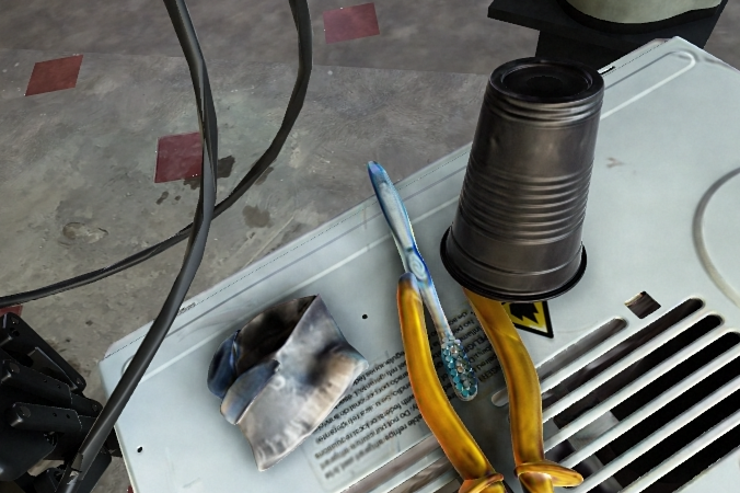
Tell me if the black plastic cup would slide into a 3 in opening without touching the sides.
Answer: Yes
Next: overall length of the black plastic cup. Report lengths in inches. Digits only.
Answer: 4.4
